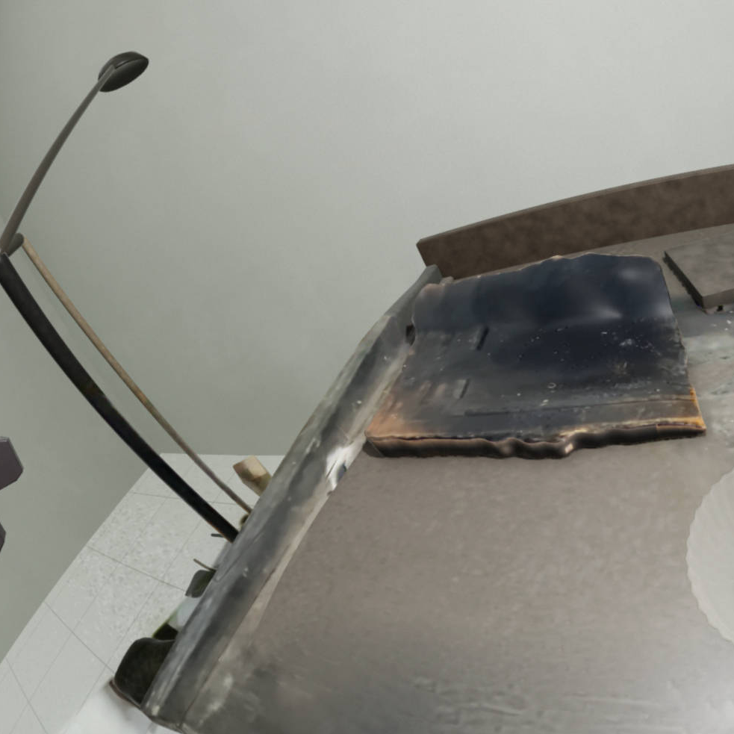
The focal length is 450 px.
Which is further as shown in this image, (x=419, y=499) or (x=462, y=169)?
(x=462, y=169)

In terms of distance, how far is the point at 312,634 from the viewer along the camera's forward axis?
0.214m

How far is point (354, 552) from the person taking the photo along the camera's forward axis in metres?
0.254

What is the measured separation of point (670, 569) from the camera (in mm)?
148

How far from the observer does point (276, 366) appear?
143.6 cm

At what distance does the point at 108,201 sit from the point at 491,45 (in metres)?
1.306

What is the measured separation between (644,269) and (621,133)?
546 mm

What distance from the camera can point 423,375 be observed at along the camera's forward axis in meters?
0.345

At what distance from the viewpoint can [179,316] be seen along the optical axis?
4.960 ft

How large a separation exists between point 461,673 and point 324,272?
40.66 inches

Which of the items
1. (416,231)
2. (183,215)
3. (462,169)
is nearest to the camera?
(462,169)

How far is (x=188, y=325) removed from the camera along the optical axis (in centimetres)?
152.0

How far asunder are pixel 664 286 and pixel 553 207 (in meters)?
0.201

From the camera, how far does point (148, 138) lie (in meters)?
1.071

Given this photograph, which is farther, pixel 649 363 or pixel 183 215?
pixel 183 215

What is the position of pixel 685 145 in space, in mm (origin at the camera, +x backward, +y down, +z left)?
(-572, -394, -548)

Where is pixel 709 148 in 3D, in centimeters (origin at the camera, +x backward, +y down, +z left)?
(-55.2, -38.8, -58.9)
